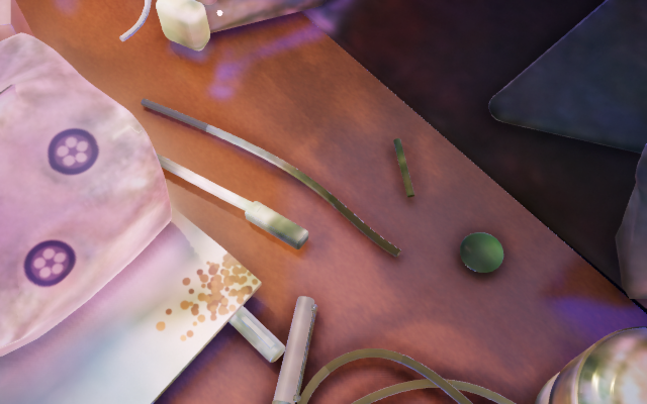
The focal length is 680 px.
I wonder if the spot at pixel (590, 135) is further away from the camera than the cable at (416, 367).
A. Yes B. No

A. Yes

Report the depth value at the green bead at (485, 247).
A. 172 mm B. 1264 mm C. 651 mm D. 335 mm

D. 335 mm

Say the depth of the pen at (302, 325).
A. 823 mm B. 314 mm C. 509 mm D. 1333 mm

B. 314 mm

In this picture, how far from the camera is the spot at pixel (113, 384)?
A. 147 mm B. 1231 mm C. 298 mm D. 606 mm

C. 298 mm

